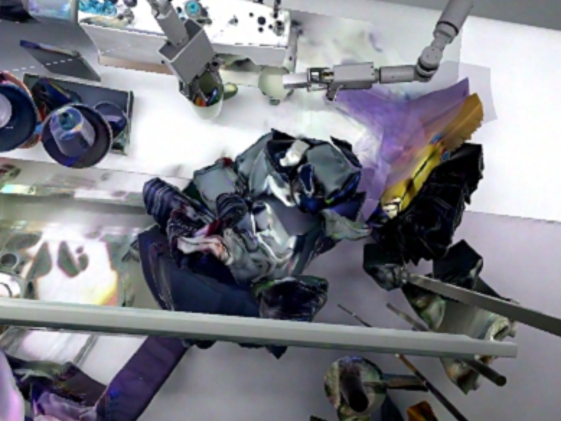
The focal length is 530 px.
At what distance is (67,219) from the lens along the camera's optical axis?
148.4 cm

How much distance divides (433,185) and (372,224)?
182 mm

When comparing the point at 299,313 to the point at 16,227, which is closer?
the point at 299,313

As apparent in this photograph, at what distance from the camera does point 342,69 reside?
47.66 inches

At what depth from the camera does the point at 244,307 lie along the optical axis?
1.13 m

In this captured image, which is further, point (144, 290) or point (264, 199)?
point (144, 290)

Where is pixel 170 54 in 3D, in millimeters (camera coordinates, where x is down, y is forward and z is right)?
(-303, 1030, -212)

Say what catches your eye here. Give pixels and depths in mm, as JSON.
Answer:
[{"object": "dark garment", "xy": [215, 266], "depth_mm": 1178}, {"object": "cloth", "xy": [452, 131], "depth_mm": 1338}, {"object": "black crumpled material", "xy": [463, 170], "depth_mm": 1277}]

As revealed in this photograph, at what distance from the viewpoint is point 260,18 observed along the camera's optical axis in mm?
1206

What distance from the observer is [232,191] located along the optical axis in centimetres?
119.7

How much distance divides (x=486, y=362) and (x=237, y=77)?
3.189ft

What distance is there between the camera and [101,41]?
4.212 feet

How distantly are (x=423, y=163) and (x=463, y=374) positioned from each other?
51.8cm

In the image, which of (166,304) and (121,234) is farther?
(121,234)

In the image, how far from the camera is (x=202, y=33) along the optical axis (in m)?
1.04

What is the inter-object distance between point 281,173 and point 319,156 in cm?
10.6

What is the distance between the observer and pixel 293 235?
46.95 inches

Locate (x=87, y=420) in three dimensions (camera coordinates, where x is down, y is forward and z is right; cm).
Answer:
(44.2, 112.7, -40.7)
